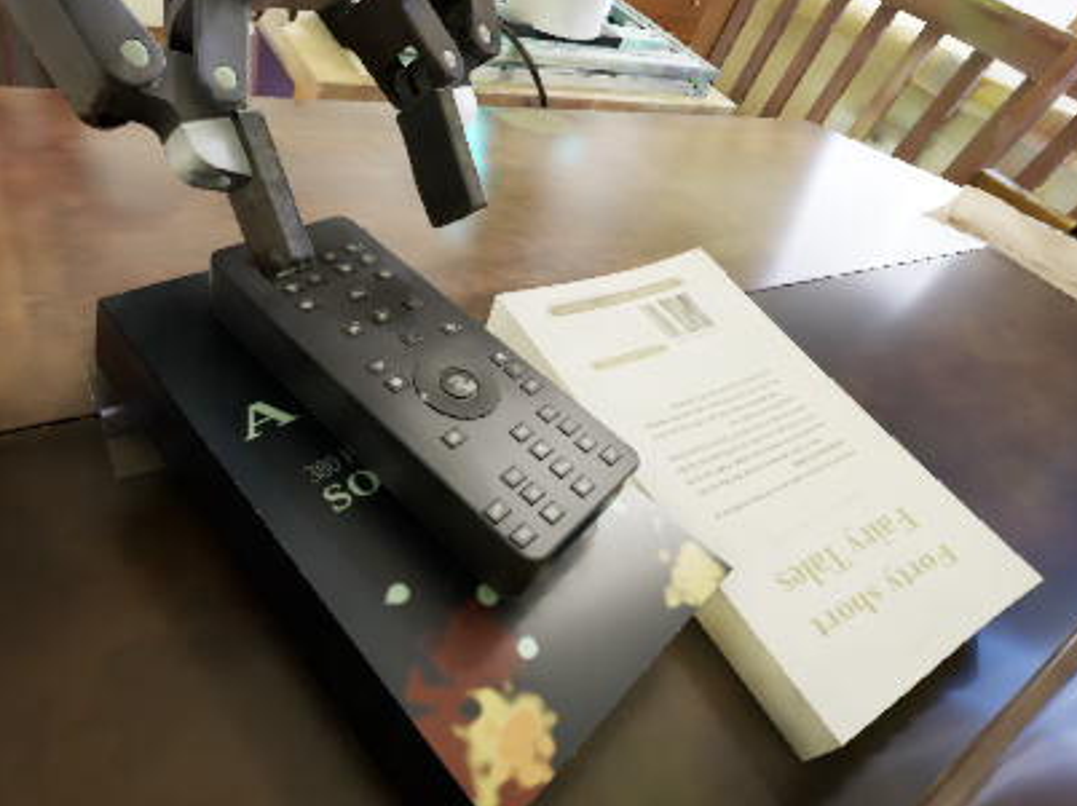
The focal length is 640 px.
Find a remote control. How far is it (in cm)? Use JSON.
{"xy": [518, 504], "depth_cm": 16.6}
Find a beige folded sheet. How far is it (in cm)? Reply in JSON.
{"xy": [1072, 269], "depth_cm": 57.6}
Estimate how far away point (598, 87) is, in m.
0.77
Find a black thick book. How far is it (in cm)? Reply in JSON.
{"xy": [529, 694], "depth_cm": 15.8}
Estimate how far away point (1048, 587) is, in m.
0.28
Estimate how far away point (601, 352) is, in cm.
27.3
